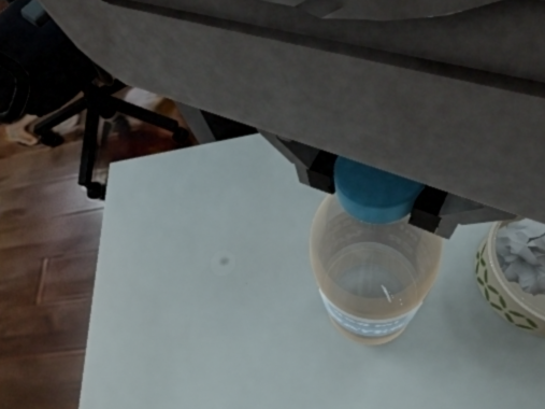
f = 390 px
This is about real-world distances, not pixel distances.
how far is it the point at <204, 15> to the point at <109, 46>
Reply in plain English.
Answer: I'd say 4.6 centimetres.
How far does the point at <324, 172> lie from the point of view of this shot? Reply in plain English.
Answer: It's 14.3 centimetres away.
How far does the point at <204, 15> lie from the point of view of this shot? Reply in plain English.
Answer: Close to 8.8 centimetres.
